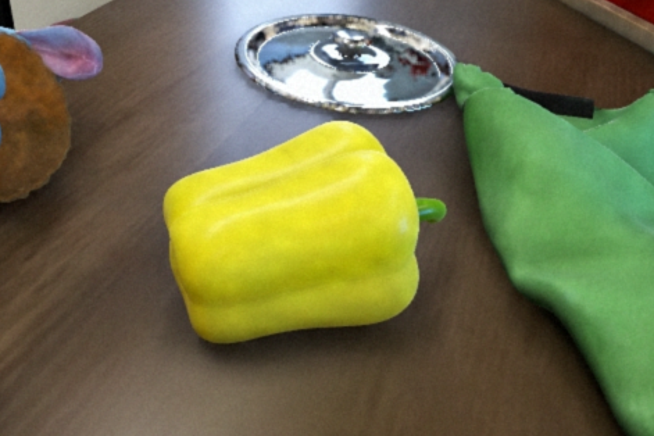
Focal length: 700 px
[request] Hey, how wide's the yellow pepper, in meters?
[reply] 0.057 metres.
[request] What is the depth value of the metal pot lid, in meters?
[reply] 0.290 metres.
